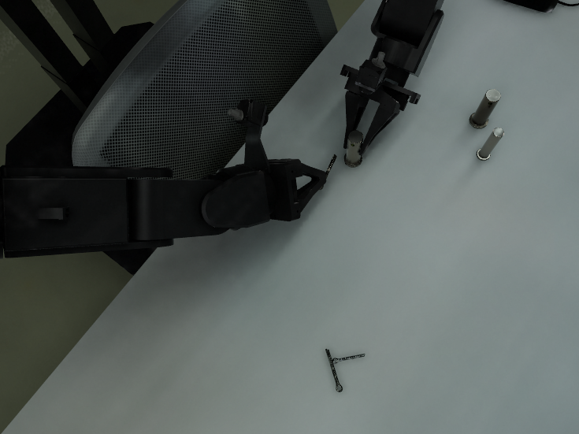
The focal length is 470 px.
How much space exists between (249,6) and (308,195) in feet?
0.937

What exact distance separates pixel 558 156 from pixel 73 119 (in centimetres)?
120.2

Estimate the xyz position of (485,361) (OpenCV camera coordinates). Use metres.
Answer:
(0.243, 0.180, 0.587)

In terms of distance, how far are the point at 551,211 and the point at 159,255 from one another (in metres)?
0.541

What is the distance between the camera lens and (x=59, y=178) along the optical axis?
1.326 feet

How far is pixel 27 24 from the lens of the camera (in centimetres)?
80.7

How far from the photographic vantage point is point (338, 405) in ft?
1.910

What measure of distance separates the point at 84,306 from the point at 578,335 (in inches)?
50.41

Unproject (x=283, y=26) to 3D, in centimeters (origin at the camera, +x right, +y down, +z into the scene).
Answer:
(-0.8, -28.4, 71.2)

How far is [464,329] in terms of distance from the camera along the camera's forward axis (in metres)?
0.602

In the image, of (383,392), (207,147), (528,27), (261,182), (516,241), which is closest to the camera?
(261,182)

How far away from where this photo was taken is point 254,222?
1.676ft

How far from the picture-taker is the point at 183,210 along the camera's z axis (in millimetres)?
467

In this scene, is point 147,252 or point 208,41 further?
point 147,252

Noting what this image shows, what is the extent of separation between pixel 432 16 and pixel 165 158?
0.386 meters

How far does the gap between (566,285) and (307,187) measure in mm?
356

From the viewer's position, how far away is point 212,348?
616 millimetres

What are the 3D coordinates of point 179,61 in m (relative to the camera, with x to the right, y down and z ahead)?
(-0.144, -0.201, 0.620)

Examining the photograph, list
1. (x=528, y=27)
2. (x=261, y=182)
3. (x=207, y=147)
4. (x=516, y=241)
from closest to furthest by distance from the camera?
(x=261, y=182)
(x=516, y=241)
(x=207, y=147)
(x=528, y=27)

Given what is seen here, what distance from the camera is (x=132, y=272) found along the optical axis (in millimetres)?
1172

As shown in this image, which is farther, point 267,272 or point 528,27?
point 528,27

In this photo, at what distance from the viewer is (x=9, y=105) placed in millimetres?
1675

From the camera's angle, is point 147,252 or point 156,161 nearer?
point 156,161
